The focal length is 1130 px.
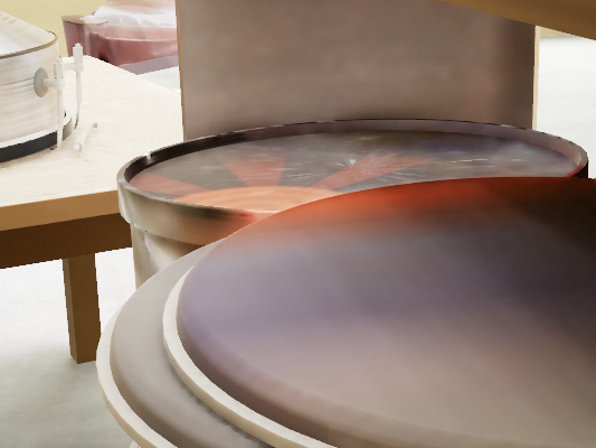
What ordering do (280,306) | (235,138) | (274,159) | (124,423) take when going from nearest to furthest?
(124,423) → (280,306) → (274,159) → (235,138)

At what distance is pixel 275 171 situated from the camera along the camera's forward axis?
611 millimetres

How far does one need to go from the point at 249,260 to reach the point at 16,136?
23.36 inches

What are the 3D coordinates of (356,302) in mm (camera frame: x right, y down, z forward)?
(17, 23, 330)

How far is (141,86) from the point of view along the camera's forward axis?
1.243 meters

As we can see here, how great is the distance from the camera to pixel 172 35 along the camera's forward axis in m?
2.152

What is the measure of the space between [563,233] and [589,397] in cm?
12.8

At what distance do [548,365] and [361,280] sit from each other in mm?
79

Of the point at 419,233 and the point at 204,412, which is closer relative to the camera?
the point at 204,412

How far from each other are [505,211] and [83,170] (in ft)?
1.739

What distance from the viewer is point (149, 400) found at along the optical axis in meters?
0.305

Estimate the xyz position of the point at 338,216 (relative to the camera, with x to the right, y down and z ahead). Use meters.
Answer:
(0.015, -0.003, 0.413)

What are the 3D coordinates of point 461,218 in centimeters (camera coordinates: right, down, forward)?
(5.9, -0.2, 40.7)

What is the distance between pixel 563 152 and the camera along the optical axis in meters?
0.628

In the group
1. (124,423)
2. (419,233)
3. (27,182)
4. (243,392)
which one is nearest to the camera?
(243,392)

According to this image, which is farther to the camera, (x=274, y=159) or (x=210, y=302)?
(x=274, y=159)

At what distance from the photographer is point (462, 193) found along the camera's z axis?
439 mm

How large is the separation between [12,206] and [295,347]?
53.7 centimetres

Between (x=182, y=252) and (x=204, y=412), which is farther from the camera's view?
(x=182, y=252)

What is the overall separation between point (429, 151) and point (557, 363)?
0.370 metres

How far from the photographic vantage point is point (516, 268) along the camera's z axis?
1.164 ft

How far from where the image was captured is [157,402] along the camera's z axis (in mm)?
302

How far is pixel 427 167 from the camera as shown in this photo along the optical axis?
23.87 inches
